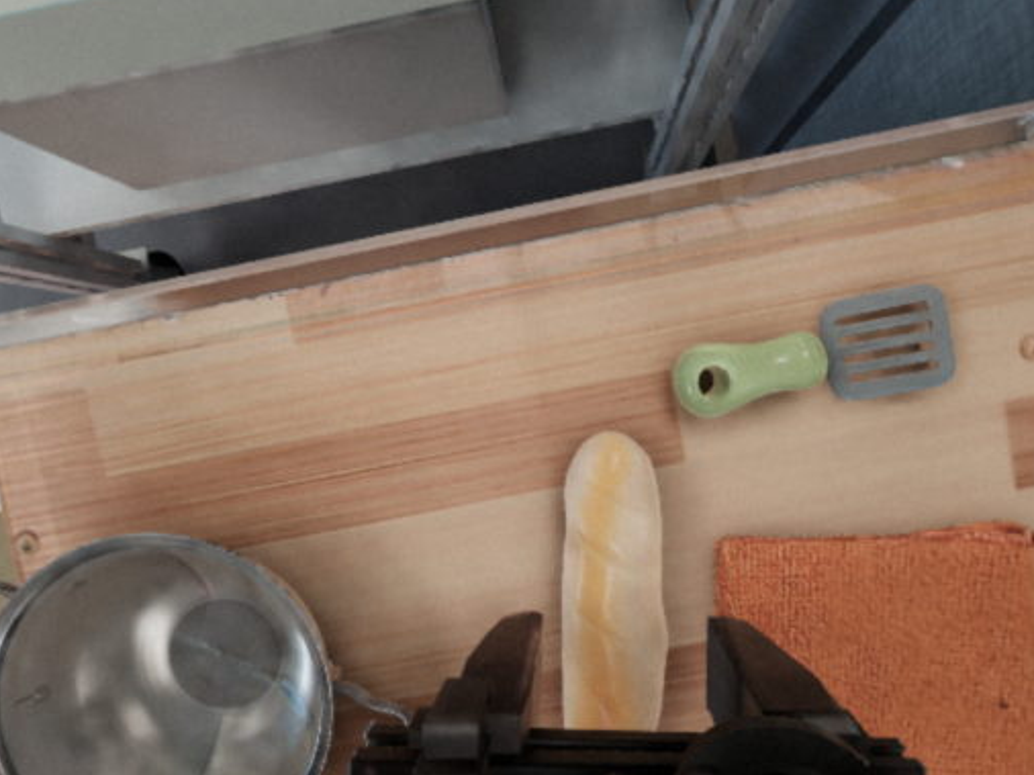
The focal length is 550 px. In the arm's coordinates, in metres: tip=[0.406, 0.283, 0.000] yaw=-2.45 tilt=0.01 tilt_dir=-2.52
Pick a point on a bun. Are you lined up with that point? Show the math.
Bun: at (626, 512)
Spot straight below the gripper: (616, 628)
Gap right in the image ≈ 0.003 m
Gap up in the image ≈ 0.034 m
Image right, in the arm's axes = (cos(yaw), sin(yaw)) = (cos(-2.45), sin(-2.45)) = (-0.770, -0.638)
Image up, in the arm's axes = (-sin(yaw), cos(yaw)) = (0.638, -0.770)
Move = gap right × image right + gap up × image up = 0.003 × (-0.770, -0.638) + 0.034 × (0.638, -0.770) = (0.019, -0.028) m
Target = tip + move = (0.406, 0.283) + (0.019, -0.028) = (0.425, 0.255) m
Distance to move = √(0.019² + (-0.028)²) = 0.034 m
Lined up (within 0.02 m)? 0.034 ≥ 0.02, so no
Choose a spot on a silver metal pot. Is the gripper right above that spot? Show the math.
Silver metal pot: at (184, 696)
Spot straight below the gripper: (616, 628)
Gap right in the image ≈ -0.140 m
Gap up in the image ≈ -0.034 m
Image right, in the arm's axes = (cos(yaw), sin(yaw)) = (cos(-2.45), sin(-2.45)) = (-0.770, -0.638)
Image up, in the arm's axes = (-sin(yaw), cos(yaw)) = (0.638, -0.770)
Move = gap right × image right + gap up × image up = -0.140 × (-0.770, -0.638) + (-0.034) × (0.638, -0.770) = (0.086, 0.116) m
Target = tip + move = (0.406, 0.283) + (0.086, 0.116) = (0.492, 0.399) m
Distance to move = √(0.086² + 0.116²) = 0.144 m
Lined up (within 0.02 m)? 0.144 ≥ 0.02, so no
